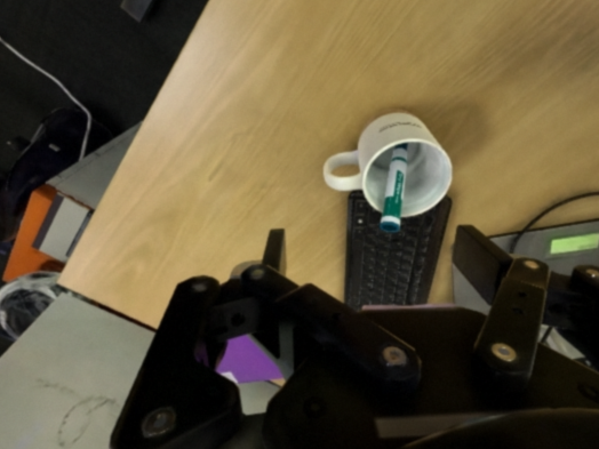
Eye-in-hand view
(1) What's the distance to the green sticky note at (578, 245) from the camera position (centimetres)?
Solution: Its depth is about 46 cm.
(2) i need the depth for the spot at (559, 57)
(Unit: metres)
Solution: The spot at (559, 57) sits about 0.33 m away.
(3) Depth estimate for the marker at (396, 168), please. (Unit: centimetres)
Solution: I'd say 34 cm.
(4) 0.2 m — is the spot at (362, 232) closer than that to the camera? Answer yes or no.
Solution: no
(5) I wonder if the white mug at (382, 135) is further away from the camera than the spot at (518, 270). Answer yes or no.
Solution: yes
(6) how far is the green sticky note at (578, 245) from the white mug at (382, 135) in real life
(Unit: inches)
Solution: Just about 15 in.
